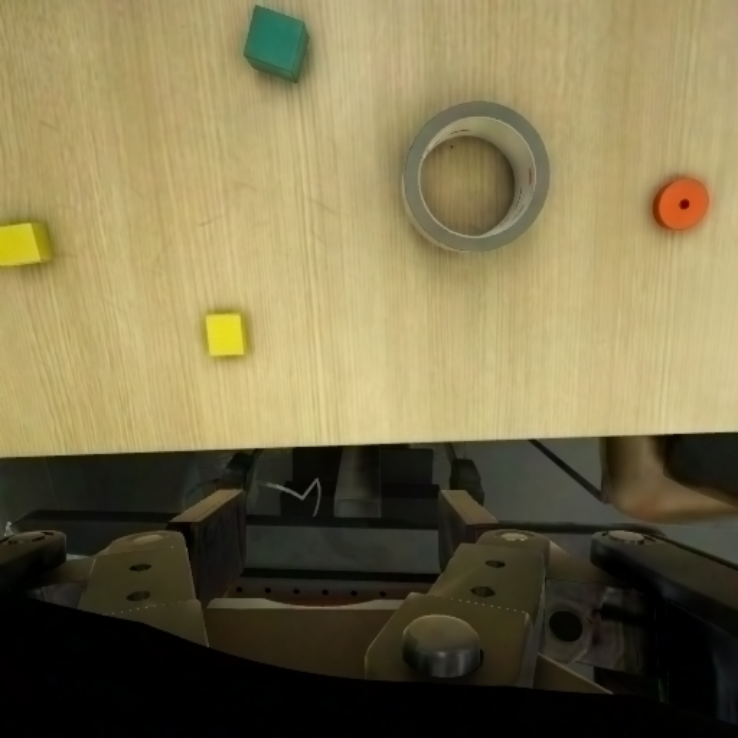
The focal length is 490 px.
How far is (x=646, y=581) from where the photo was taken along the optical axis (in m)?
0.075

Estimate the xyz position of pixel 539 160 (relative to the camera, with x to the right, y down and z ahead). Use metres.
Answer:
(0.111, -0.135, 0.321)

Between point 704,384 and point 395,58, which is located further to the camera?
point 704,384

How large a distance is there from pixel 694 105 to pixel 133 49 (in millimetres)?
405

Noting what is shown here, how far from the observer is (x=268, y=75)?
1.170ft

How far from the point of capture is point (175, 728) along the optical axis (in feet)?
0.051

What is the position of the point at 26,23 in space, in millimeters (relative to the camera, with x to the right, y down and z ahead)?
(-245, -247, 353)

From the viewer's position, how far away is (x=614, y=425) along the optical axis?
411 millimetres

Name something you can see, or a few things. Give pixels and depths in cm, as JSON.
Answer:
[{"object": "green block", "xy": [284, 58], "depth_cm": 33.1}, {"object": "orange ring", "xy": [668, 201], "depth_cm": 36.0}]

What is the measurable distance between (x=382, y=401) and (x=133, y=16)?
335 millimetres

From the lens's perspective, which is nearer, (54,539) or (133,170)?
(54,539)

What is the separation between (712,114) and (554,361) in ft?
0.679

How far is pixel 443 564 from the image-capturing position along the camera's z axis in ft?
0.418

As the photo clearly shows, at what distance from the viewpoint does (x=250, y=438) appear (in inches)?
16.60

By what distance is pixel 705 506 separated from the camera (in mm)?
697

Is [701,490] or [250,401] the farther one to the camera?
[701,490]

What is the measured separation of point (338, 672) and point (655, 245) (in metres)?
0.415

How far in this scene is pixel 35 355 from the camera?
40.9 cm
